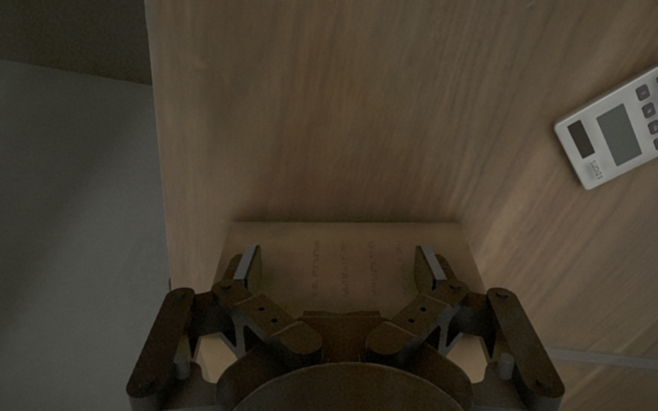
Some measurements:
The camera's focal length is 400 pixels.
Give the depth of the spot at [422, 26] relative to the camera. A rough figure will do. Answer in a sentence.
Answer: The spot at [422, 26] has a depth from the camera of 19 cm.
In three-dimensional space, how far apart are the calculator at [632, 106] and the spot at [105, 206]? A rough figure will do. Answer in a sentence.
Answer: As the crow flies, the calculator at [632, 106] to the spot at [105, 206] is 76 cm.
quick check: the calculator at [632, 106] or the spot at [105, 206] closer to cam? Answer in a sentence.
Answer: Between the calculator at [632, 106] and the spot at [105, 206], the one closer to the camera is the calculator at [632, 106].
